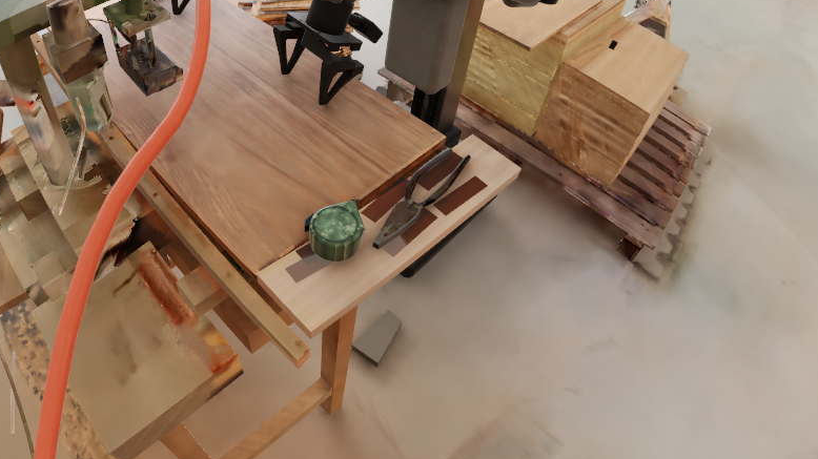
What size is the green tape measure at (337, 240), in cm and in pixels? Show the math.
Real size ≈ 6.1 cm
Edges: (329, 206), (343, 260)
Apparent size = sqrt((343 - 329)^2 + (260 - 206)^2) = 56 px
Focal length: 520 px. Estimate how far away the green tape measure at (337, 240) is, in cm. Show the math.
Distance from the camera = focal length * real size / apparent size = 520 * 6.1 / 56 = 56.6 cm
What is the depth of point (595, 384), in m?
1.304
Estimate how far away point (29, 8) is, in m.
0.432
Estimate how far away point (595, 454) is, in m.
1.162
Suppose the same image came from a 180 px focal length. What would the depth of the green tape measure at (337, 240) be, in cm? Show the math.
Distance from the camera = focal length * real size / apparent size = 180 * 6.1 / 56 = 19.6 cm
